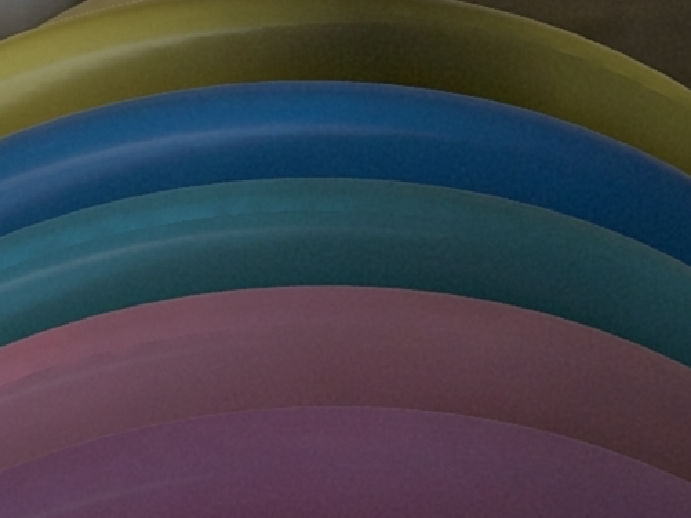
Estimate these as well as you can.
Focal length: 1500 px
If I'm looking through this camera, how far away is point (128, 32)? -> 0.076 m
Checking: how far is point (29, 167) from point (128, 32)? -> 0.010 m
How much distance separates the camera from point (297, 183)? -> 0.069 m
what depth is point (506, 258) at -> 0.069 m
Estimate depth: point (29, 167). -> 0.071 m
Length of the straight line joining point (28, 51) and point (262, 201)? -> 0.017 m
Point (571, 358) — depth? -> 0.066 m
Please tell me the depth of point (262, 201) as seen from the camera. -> 0.068 m
